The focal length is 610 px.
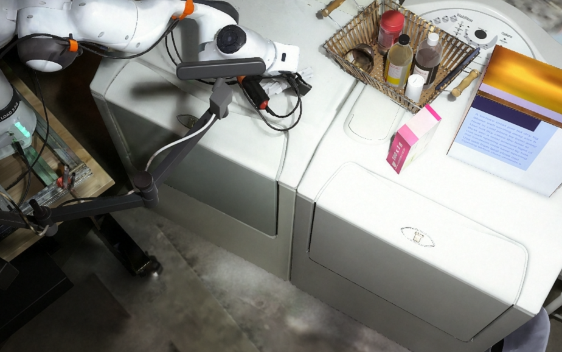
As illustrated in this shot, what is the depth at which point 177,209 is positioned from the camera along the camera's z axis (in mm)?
2314

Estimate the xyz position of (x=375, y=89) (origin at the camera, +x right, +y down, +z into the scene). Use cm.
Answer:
(26.1, -23.9, 168.6)

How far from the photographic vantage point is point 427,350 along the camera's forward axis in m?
2.146

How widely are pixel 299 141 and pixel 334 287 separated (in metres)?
0.689

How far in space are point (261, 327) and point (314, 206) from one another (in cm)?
80.1

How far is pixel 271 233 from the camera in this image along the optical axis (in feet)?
6.622

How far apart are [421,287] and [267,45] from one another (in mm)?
799

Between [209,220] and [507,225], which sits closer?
[507,225]

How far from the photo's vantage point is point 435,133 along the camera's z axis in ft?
5.360

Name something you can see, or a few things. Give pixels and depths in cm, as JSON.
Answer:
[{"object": "large rectangular box", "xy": [547, 127], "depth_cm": 134.1}, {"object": "clear bottle", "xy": [398, 56], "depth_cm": 156.1}, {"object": "wicker basket", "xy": [427, 98], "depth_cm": 164.6}, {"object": "washing machine door", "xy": [366, 242], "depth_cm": 166.4}]

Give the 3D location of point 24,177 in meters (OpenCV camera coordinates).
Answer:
(-0.713, 0.004, 1.719)

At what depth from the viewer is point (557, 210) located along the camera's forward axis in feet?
5.016

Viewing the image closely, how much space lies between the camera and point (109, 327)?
2.299 meters

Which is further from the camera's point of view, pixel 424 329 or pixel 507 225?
pixel 424 329

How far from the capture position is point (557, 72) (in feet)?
4.547

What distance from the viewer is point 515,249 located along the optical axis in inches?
59.09

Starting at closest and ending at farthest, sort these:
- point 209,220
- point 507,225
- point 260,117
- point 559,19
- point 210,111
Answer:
point 210,111 → point 507,225 → point 260,117 → point 559,19 → point 209,220

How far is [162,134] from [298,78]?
458 mm
